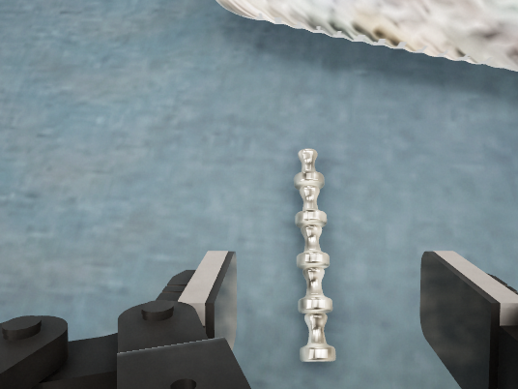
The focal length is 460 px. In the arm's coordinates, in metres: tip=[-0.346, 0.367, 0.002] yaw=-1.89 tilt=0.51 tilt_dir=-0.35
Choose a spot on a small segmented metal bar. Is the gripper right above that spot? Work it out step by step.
Small segmented metal bar: pixel (313, 183)
Where the gripper would land: (313, 318)
Offset right in the image ≈ 0.002 m
Offset up in the image ≈ 0.049 m
Image right, in the arm's axes = (cos(yaw), sin(yaw)) = (cos(-1.89), sin(-1.89)) = (-0.314, -0.949)
Image up, in the arm's axes = (-sin(yaw), cos(yaw)) = (0.949, -0.314)
Move = offset right × image right + offset up × image up = 0.002 × (-0.314, -0.949) + 0.049 × (0.949, -0.314) = (0.046, -0.017) m
Target = tip + move = (-0.346, 0.367) + (0.046, -0.017) = (-0.300, 0.350) m
Distance to move = √(0.046² + (-0.017)²) = 0.049 m
Lined up (within 0.02 m)? 0.049 ≥ 0.02, so no
